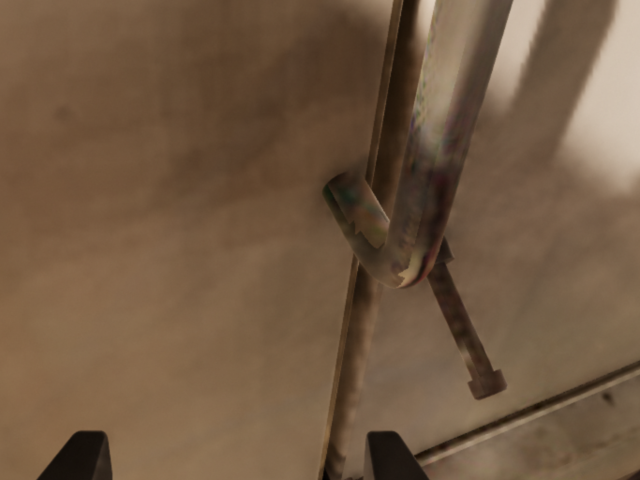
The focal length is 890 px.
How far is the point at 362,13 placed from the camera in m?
0.18

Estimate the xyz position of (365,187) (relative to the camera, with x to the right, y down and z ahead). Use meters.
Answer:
(0.012, -0.013, 0.229)

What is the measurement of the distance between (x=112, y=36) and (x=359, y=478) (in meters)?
0.34

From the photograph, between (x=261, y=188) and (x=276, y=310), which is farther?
(x=276, y=310)

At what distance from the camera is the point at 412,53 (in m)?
0.21

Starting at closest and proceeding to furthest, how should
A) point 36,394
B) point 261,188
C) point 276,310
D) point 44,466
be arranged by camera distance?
point 261,188 < point 36,394 < point 276,310 < point 44,466

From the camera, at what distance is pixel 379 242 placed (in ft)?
0.71

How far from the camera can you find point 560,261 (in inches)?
13.42

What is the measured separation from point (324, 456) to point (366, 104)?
0.788 feet

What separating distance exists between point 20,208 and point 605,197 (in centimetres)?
20.3

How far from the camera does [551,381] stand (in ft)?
1.53

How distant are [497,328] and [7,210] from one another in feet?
0.77

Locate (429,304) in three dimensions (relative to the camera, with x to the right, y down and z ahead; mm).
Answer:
(38, 22, 322)

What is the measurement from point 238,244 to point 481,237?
0.310 ft

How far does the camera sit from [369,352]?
334 millimetres

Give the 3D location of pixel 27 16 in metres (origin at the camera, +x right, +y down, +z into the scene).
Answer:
(-0.050, -0.038, 0.148)

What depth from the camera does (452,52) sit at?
14.4cm

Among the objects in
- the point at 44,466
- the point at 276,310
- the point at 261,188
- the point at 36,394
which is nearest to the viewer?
the point at 261,188

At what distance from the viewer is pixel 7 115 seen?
0.17m

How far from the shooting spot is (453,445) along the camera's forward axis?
0.47 m

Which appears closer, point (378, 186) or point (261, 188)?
point (261, 188)

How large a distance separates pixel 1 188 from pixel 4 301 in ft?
0.14

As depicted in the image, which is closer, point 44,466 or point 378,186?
point 378,186
